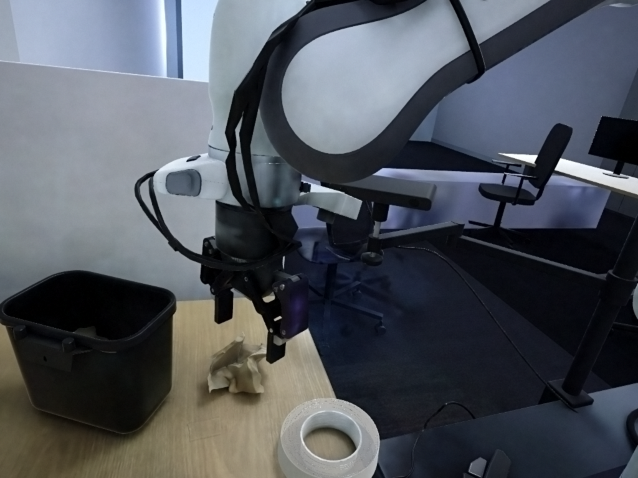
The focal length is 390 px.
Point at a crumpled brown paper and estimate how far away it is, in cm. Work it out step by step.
Location: (237, 376)
Opposite edges: (236, 338), (236, 392)
Size in the image = 392 - 338 = 54 px
True size ~ 8.0 cm
Depth = focal length * true size / size in the image = 390 * 8.0 / 54 = 57.8 cm
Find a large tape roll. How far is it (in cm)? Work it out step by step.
Location: (290, 439)
Opposite edges: (279, 437), (379, 437)
Size in the image = 379 - 279 = 100 px
True size ~ 13.1 cm
Depth = focal length * true size / size in the image = 390 * 13.1 / 100 = 51.1 cm
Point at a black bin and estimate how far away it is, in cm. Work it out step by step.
Location: (140, 352)
Opposite edges: (69, 418), (102, 273)
Size in the image = sqrt((102 - 69)**2 + (418 - 273)**2) = 149 px
True size ~ 19.1 cm
Depth = focal length * true size / size in the image = 390 * 19.1 / 149 = 50.0 cm
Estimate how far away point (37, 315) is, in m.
0.53
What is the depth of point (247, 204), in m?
0.32
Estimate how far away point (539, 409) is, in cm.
76.2
